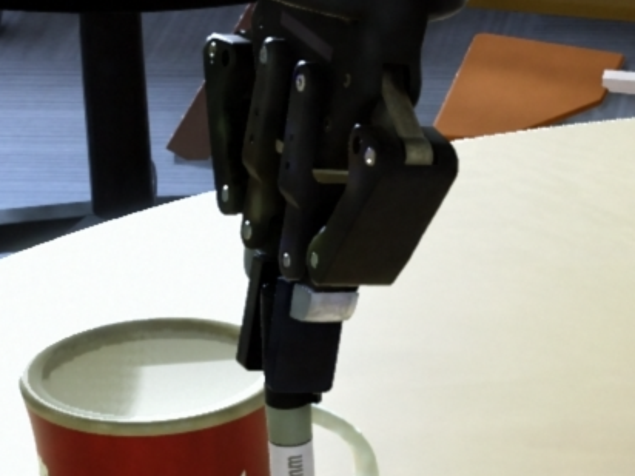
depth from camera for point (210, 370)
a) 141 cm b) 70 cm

a

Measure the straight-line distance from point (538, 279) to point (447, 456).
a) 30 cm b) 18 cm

b

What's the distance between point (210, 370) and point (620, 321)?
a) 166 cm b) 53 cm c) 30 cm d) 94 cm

c

